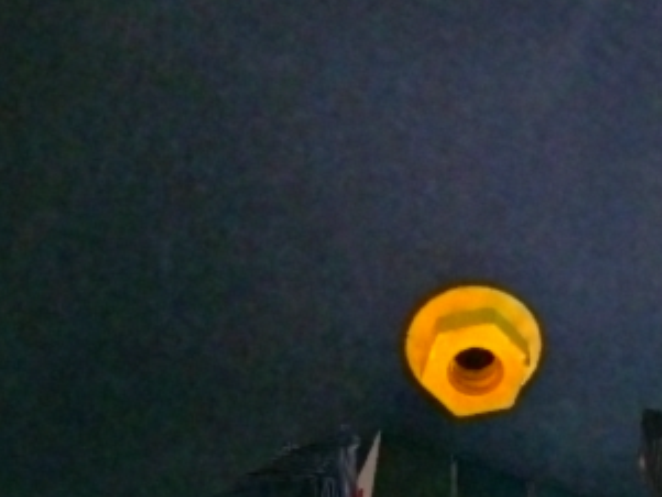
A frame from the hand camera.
camera depth of the yellow nut at x=502, y=319: 0.176 meters
pixel x=141, y=368 observed depth: 0.202 meters
point-to-point distance pixel x=86, y=221–the yellow nut at x=502, y=319: 0.100 meters
deeper of pixel x=555, y=183 and pixel x=104, y=304: Pixel x=104, y=304
lens-to-pixel x=86, y=221 distance: 0.188 meters
pixel x=284, y=317 camera distance: 0.191 meters
pixel x=104, y=304 / pixel x=555, y=183 distance: 0.113 meters
